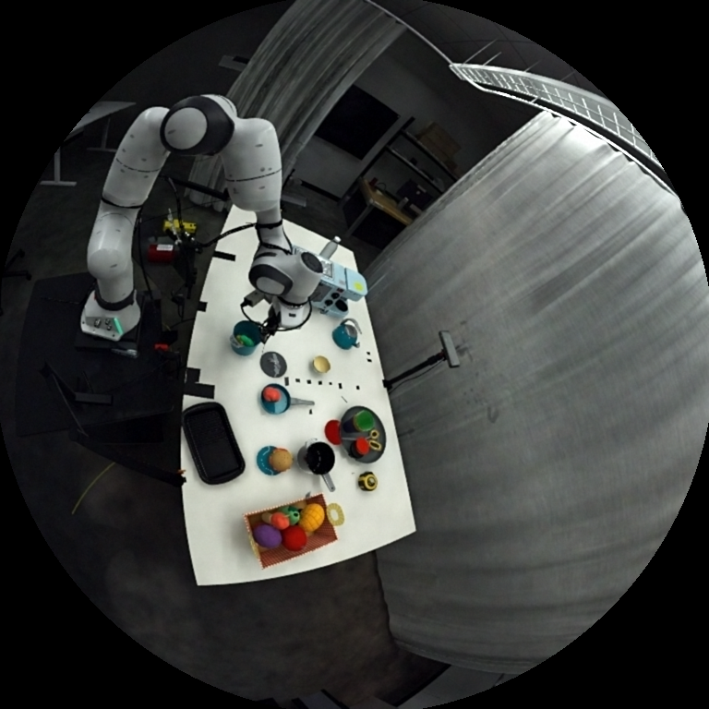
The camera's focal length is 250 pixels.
<question>Can you tell how far the teal pan at (x=274, y=406) is from the camera? Tell me briefly.</question>
<answer>The camera is 84.4 cm from the teal pan at (x=274, y=406).</answer>
<question>Estimate the true distance between the teal pan at (x=274, y=406) and the teal kettle at (x=343, y=342). Tell me briefly.</question>
<answer>It's about 45.9 cm.</answer>
<question>what is distance of the black baking tray at (x=201, y=435) to the camera
Tell me briefly.</question>
<answer>Roughly 64.2 cm.</answer>
<question>How far from the camera would you say the purple toy fruit at (x=273, y=539) is? Tell me briefly.</question>
<answer>The depth is 50.7 cm.</answer>
<question>From the camera, how far is the red toy fruit at (x=297, y=538)? Tell me briefly.</question>
<answer>Somewhere near 53.1 cm.</answer>
